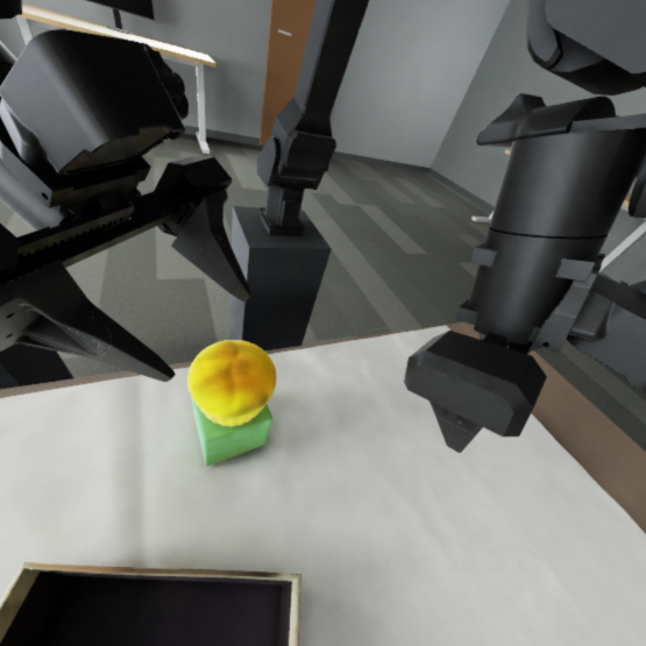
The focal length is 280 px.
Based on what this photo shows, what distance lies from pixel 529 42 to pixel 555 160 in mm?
58

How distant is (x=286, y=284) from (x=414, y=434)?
31.4 cm

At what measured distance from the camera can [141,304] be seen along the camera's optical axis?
4.413 ft

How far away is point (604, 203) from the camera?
5.82 inches

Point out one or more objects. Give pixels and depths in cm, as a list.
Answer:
- green cube (248, 434): 24.3 cm

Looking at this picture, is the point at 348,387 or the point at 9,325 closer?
the point at 9,325

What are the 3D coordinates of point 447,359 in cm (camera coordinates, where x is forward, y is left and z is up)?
(15.2, -6.5, -2.1)

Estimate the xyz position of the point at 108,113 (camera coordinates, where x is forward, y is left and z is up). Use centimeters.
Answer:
(10.3, 8.0, 7.6)

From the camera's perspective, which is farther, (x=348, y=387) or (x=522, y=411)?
(x=348, y=387)

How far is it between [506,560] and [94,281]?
1.801 metres

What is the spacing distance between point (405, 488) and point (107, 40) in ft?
1.230

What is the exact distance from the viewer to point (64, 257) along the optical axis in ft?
0.442

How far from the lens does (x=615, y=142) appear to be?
13.7 cm

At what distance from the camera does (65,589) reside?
0.171 metres

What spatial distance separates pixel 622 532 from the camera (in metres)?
0.321

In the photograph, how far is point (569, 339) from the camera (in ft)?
0.560

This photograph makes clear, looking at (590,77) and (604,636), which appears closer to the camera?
(590,77)

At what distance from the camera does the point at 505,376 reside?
0.139 meters
